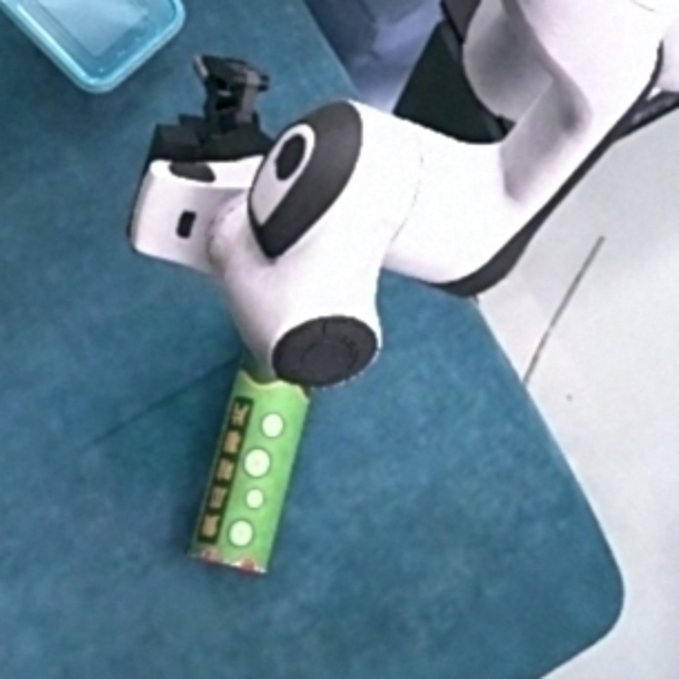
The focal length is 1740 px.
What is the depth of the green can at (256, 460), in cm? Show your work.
True span ≈ 6.4 cm
Edges: (217, 449), (291, 471)
Apparent span = √((291 - 217)² + (471 - 449)²) = 77 px
Distance = focal length × true span / apparent span = 1740 × 6.4 / 77 = 144.6 cm
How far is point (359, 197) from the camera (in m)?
1.082
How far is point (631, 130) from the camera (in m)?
2.223
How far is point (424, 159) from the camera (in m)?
1.111
